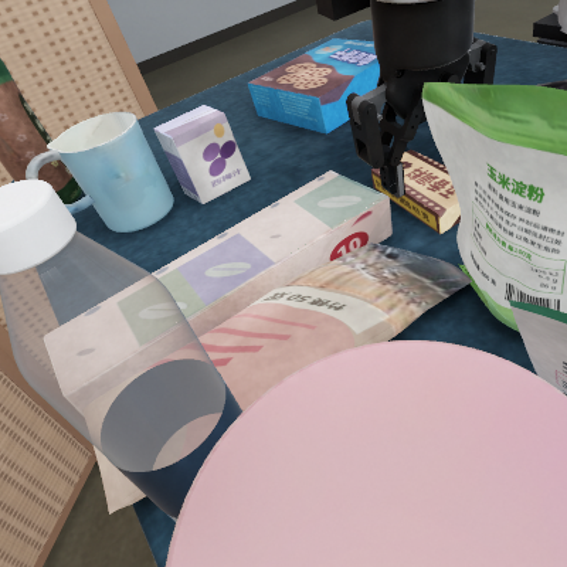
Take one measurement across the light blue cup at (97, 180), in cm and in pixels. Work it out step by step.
True size: about 11.9 cm
Edges: (71, 127), (123, 232)
Size in pixels = sqrt((123 - 71)^2 + (232 - 127)^2) = 117 px
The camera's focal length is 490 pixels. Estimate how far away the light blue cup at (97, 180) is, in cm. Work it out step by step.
Distance = focal length * true size / size in pixels = 490 * 11.9 / 117 = 49.8 cm
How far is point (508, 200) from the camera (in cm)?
26.6
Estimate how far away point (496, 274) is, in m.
0.303
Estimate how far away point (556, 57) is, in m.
0.662
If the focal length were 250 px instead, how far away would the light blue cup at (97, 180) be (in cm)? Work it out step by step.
Distance = focal length * true size / size in pixels = 250 * 11.9 / 117 = 25.4 cm
